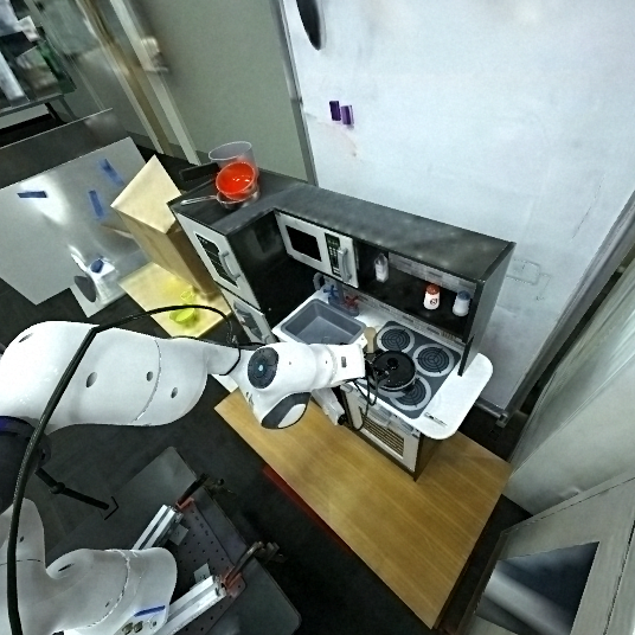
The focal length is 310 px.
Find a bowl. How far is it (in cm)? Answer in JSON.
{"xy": [241, 174], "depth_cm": 89.2}
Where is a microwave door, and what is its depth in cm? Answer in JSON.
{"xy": [322, 254], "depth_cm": 82.2}
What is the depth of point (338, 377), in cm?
57.7
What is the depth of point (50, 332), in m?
0.288
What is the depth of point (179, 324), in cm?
138.2
